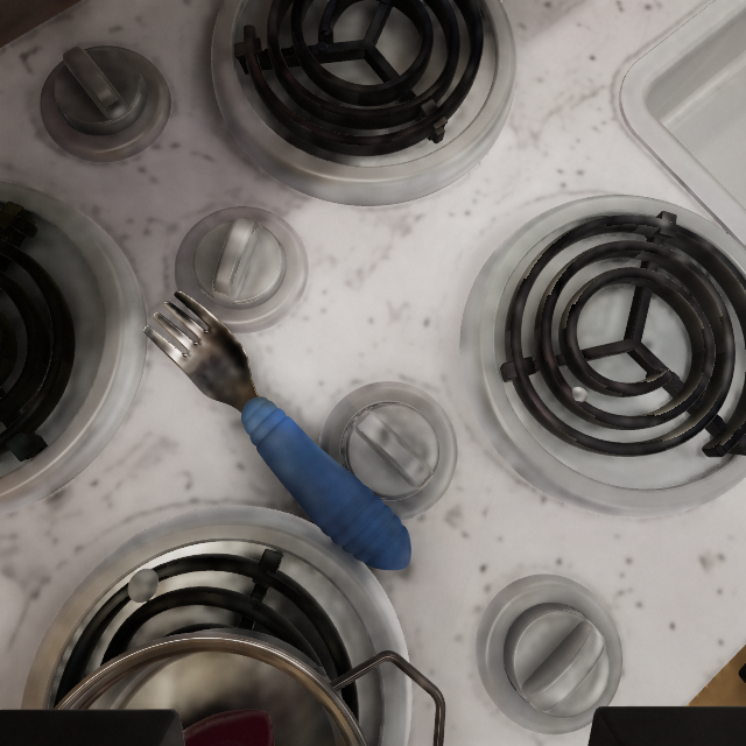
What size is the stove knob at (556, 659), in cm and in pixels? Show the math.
True size ≈ 3.5 cm
Opposite edges: (521, 695), (593, 623)
Apparent size = √((593 − 521)² + (695 − 623)²) = 102 px
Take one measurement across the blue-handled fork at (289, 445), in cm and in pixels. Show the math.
True size ≈ 11.6 cm
Opposite edges: (194, 341), (401, 569)
Apparent size = √((401 − 194)² + (569 − 341)²) = 308 px
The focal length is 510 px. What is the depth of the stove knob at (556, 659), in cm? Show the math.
Depth = focal length × true size ÷ apparent size = 510 × 3.5 ÷ 102 = 17.5 cm
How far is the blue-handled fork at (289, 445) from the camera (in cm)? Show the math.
Depth = focal length × true size ÷ apparent size = 510 × 11.6 ÷ 308 = 19.2 cm
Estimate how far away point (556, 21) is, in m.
0.239
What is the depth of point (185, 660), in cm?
16.7
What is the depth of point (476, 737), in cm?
18.5
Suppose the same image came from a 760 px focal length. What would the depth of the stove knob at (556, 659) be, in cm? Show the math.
Depth = focal length × true size ÷ apparent size = 760 × 3.5 ÷ 102 = 26.1 cm
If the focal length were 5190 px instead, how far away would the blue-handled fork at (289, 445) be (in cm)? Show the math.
Depth = focal length × true size ÷ apparent size = 5190 × 11.6 ÷ 308 = 195.5 cm
